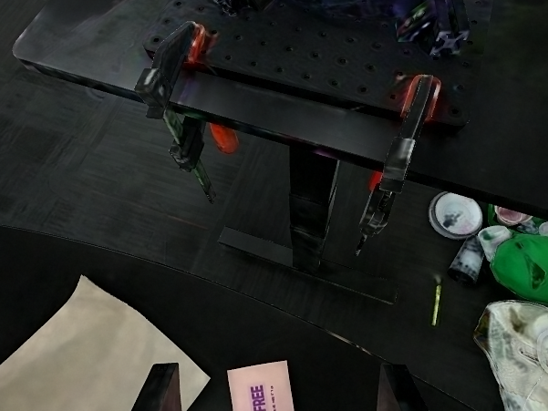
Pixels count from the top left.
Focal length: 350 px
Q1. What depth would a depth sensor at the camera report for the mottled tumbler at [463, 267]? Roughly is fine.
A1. 1.1 metres.

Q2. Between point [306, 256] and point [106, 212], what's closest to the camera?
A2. Point [306, 256].

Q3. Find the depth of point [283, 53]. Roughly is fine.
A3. 0.3 metres.

